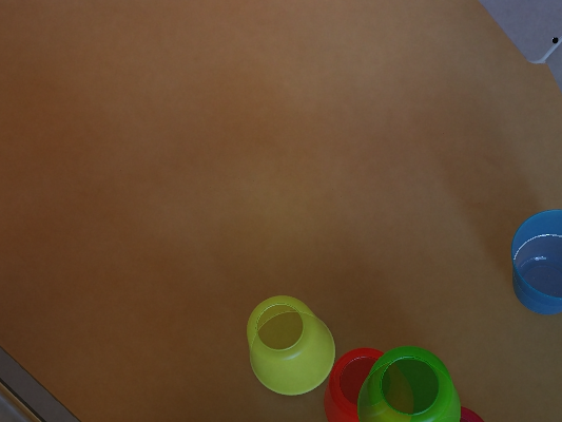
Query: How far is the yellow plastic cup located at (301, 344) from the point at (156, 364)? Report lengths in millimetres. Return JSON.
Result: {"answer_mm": 167}
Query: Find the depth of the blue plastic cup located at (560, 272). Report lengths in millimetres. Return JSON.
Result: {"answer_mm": 693}
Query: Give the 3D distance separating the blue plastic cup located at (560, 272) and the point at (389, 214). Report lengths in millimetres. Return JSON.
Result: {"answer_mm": 169}
